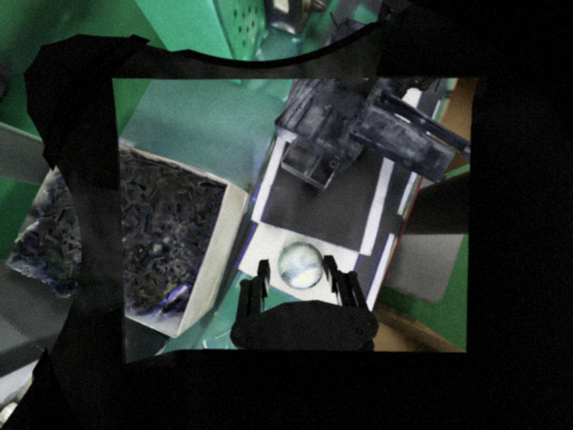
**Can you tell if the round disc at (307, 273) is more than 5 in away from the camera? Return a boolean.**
True

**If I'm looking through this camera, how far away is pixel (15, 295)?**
Maybe 162 mm.

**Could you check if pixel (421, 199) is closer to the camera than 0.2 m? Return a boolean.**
False

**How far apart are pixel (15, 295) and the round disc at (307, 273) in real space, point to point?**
I get 271 mm.

